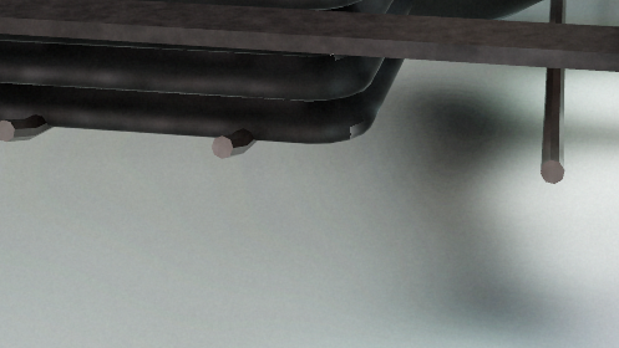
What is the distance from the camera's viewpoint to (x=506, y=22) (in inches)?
8.42

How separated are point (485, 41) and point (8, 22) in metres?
0.082

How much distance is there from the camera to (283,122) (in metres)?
0.250

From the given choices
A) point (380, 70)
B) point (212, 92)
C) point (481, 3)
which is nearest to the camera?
point (212, 92)

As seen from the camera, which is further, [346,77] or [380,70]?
[380,70]

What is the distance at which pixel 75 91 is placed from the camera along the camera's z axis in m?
0.262

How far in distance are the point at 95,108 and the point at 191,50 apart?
0.025 metres

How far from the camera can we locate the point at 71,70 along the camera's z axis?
25.6 cm

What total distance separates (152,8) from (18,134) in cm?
4.1

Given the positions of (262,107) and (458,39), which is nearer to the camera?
(458,39)

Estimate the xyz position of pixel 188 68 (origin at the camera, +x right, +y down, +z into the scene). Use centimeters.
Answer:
(-2.3, -2.0, 25.1)

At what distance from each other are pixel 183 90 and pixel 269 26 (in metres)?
0.040

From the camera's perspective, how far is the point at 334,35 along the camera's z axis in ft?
0.692

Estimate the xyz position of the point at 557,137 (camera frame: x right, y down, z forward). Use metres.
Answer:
(0.047, -0.007, 0.249)

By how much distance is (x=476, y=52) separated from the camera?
20.5 centimetres

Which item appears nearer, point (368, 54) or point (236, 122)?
point (368, 54)

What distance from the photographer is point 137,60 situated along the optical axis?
0.254m

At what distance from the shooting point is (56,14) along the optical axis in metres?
0.226

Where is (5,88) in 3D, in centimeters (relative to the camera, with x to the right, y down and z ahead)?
(-6.2, -1.7, 26.5)

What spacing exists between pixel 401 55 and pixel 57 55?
3.20 inches

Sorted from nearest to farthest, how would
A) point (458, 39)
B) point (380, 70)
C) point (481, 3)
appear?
point (458, 39)
point (380, 70)
point (481, 3)

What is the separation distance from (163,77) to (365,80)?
1.53 inches

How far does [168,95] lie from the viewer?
25.7cm
